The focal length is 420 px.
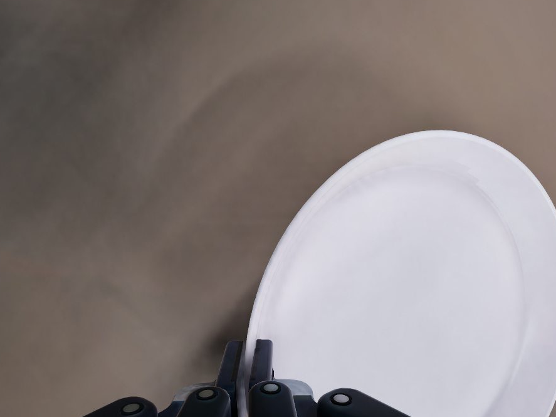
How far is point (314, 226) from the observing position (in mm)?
175

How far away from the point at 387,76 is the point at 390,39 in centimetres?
2.0

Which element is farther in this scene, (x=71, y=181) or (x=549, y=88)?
(x=549, y=88)

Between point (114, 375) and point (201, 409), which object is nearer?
point (201, 409)

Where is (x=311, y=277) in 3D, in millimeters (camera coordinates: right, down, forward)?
(14, 29, 176)

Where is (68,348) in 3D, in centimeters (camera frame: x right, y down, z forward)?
(-9.5, 6.3, 18.8)

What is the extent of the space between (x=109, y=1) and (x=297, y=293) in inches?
5.93

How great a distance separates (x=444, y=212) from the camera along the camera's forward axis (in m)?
0.203

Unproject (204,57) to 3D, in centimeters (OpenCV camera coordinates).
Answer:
(-3.5, -7.1, 19.7)

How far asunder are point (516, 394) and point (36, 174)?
26.4 centimetres

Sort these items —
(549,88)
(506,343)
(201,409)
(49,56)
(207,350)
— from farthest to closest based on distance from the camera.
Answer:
(549,88) → (506,343) → (207,350) → (49,56) → (201,409)

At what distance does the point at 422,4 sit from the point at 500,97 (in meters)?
0.073

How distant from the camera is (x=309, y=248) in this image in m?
0.175

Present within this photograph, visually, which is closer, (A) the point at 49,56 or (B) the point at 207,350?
(A) the point at 49,56

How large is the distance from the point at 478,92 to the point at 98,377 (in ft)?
0.830

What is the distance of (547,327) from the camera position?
0.224 meters

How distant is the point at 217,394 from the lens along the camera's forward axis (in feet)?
0.365

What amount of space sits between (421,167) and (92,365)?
7.01 inches

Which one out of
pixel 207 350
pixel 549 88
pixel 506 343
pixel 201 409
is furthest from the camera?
pixel 549 88

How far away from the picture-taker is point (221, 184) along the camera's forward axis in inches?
7.98

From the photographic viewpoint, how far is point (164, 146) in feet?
0.636

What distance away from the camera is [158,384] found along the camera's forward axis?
0.657 feet

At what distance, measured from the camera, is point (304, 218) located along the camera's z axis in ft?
0.495
